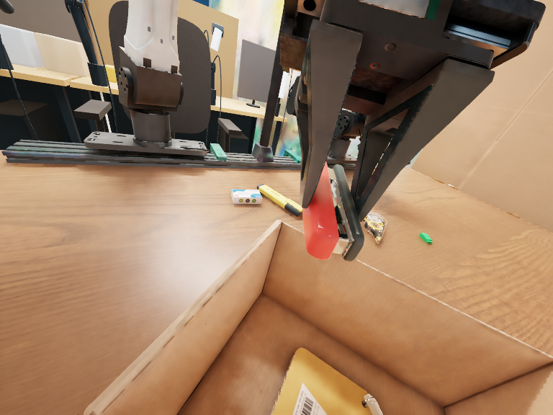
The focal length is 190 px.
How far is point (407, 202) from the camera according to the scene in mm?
549

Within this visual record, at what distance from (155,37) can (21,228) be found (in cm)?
29.3

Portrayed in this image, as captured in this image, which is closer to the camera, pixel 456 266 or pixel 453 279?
pixel 453 279

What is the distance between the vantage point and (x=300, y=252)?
16.5cm

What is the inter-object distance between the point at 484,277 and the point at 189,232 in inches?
19.29

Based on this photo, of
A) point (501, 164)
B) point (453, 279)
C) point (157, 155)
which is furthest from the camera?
point (501, 164)

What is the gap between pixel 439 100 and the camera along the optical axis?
7.9 cm

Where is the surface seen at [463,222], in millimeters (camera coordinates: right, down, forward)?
(498, 41, 511)

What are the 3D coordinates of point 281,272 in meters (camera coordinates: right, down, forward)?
(0.005, 0.063, 0.186)

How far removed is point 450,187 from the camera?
2.621ft

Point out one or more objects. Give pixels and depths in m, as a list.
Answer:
- yellow highlighter (266, 191): 0.390 m

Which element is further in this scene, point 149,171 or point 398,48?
point 149,171

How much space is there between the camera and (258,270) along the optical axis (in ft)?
0.524

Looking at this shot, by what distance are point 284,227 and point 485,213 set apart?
2.647 feet

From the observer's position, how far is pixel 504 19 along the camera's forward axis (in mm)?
75

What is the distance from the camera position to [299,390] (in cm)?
13.8

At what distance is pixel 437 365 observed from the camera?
0.482 feet

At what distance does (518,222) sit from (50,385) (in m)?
1.053
